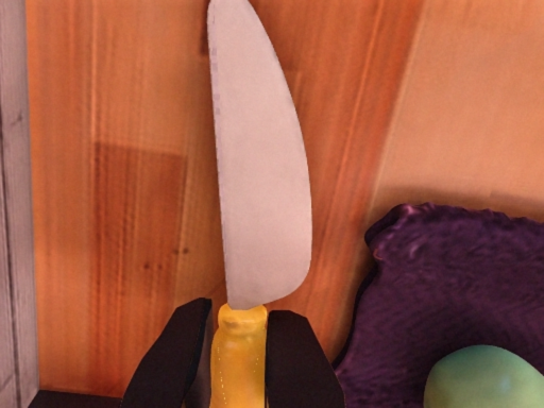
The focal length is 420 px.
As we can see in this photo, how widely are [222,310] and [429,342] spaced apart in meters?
0.076

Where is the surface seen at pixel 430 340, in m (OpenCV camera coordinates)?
(0.055, 0.047, 0.145)

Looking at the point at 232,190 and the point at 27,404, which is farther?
the point at 27,404

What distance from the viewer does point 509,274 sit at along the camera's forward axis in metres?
0.134

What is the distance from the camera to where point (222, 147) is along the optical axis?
0.343 feet

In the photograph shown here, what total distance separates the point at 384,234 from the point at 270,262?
1.47 inches

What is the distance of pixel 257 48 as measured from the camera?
0.319 ft

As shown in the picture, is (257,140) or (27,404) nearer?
(257,140)

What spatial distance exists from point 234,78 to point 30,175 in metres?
0.077

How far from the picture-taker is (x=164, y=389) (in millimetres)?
92

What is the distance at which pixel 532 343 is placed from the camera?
0.146 meters

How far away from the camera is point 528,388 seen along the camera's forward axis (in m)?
0.118

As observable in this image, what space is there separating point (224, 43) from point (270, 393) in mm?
79

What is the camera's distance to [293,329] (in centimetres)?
11.5

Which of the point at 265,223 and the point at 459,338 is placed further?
the point at 459,338

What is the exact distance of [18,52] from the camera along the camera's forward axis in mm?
115

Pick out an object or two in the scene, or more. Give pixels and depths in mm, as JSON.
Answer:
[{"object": "knife", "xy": [266, 146], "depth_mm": 104}]

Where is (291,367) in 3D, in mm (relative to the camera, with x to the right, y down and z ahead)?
(5, 39, 99)
